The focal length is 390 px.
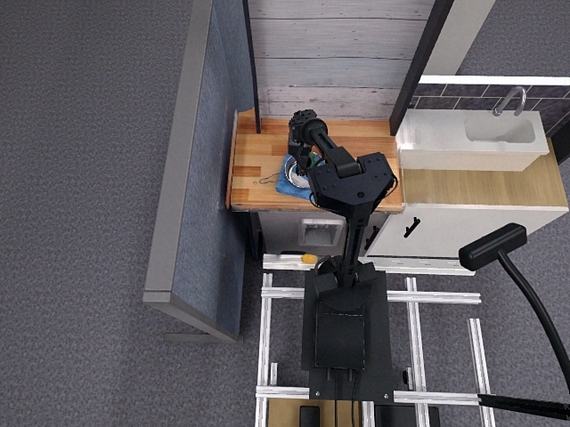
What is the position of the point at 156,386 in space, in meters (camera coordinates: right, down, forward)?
(-0.435, 0.585, 1.316)

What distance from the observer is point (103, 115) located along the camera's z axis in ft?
5.72

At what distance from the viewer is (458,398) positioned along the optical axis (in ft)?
2.46

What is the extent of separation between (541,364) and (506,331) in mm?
145

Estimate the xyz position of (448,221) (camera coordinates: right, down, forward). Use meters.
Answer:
(0.464, 0.022, 1.108)

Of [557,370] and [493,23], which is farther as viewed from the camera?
[493,23]

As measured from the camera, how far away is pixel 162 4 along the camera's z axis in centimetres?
199.7

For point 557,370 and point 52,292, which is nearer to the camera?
point 557,370

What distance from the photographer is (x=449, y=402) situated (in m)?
0.74

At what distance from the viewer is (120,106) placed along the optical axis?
1760 mm

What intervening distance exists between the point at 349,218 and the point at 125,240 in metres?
1.25

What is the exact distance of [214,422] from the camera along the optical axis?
1272mm

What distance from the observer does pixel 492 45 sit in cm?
185.7

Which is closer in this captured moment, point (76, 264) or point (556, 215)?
point (556, 215)

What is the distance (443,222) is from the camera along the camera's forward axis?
1122 mm

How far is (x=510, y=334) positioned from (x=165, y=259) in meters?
1.28

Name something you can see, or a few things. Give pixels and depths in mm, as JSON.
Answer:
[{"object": "silver metal pan", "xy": [297, 180], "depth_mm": 921}]

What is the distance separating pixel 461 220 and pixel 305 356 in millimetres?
620
